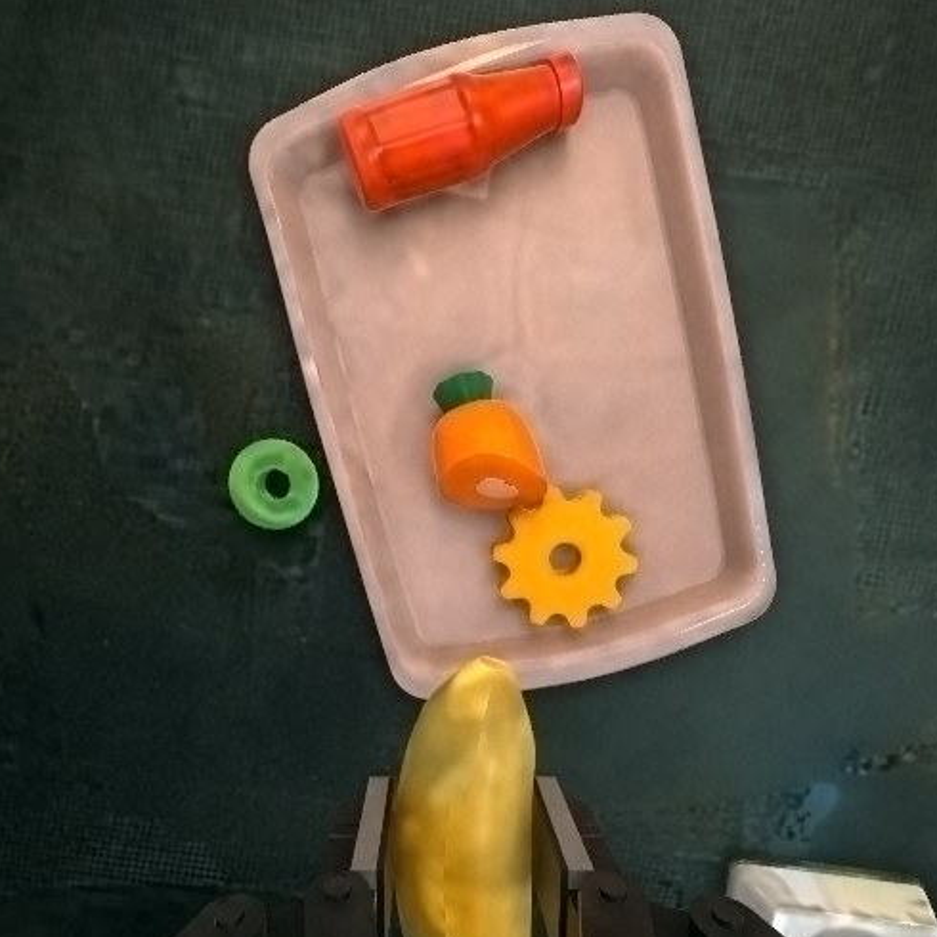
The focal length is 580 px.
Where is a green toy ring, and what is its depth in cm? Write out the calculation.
Position in the image: (255, 465)
Edges: (229, 484), (319, 484)
Size in pixels = 319 - 229 = 90 px
Real size: about 3.3 cm
Distance from the camera = focal length * real size / size in pixels = 580 * 3.3 / 90 = 21.3 cm
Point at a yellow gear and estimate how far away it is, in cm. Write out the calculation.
Position in the image: (588, 574)
Edges: (499, 592), (629, 522)
Size in pixels = sqrt((629 - 499)^2 + (592 - 522)^2) = 148 px
Real size: about 5.4 cm
Distance from the camera = focal length * real size / size in pixels = 580 * 5.4 / 148 = 21.2 cm
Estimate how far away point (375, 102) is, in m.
0.183
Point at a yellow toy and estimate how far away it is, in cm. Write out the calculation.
Position in the image: (482, 848)
Edges: (394, 841), (531, 844)
Size in pixels = sqrt((531 - 394)^2 + (844 - 841)^2) = 137 px
Real size: about 3.3 cm
Distance from the camera = focal length * real size / size in pixels = 580 * 3.3 / 137 = 14.0 cm
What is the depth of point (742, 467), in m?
0.212
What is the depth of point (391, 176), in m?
0.187
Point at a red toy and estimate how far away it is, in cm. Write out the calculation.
Position in the image: (389, 136)
Edges: (348, 165), (583, 86)
Size in pixels = sqrt((583 - 348)^2 + (165 - 86)^2) = 248 px
Real size: about 7.8 cm
Distance from the camera = focal length * real size / size in pixels = 580 * 7.8 / 248 = 18.2 cm
